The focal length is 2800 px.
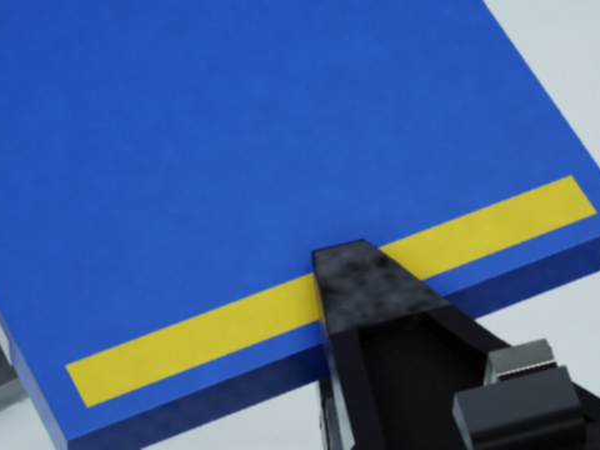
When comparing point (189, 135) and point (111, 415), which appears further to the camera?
point (189, 135)

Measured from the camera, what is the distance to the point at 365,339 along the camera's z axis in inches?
19.69

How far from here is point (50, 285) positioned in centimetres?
51.3

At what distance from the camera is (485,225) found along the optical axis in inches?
20.60

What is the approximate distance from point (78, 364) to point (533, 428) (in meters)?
0.124

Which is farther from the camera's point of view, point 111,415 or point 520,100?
point 520,100

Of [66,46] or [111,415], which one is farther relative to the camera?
[66,46]

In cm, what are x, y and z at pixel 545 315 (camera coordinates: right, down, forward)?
(6.7, 2.5, 76.6)

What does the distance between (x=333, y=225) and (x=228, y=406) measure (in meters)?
0.041

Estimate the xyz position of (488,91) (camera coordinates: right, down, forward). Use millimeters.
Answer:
(37, -26, 543)

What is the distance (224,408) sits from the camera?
508 mm

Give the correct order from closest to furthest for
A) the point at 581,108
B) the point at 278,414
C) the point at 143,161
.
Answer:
the point at 143,161 → the point at 278,414 → the point at 581,108

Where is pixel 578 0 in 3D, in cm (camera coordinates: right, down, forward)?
(8.3, -6.7, 83.9)

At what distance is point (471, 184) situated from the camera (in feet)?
1.736

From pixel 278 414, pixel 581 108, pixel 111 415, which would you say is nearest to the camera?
pixel 111 415

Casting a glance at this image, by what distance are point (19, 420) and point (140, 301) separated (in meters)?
0.236

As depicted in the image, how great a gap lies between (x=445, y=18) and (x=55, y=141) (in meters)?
0.082

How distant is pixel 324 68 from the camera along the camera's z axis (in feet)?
1.792

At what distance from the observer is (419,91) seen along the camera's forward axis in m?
0.543

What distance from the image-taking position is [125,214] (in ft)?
1.716

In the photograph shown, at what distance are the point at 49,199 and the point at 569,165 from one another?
9.9 cm

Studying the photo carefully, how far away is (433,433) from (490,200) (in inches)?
2.36

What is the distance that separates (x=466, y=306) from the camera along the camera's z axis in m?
0.520
